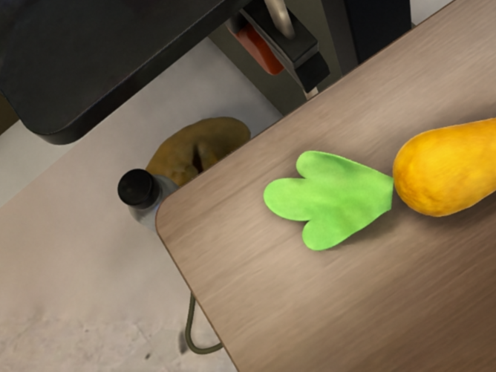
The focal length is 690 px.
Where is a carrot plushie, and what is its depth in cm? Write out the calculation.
Position in the image: (478, 167)
Endpoints: (429, 130), (452, 213)
Size in pixels = sqrt((452 - 429)**2 + (213 - 130)**2) = 86 px
Physical size ~ 4.1 cm
Depth = focal length * physical size / size in pixels = 690 * 4.1 / 86 = 32.9 cm
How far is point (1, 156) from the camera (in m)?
1.254
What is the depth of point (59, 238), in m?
1.175
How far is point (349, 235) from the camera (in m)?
0.344
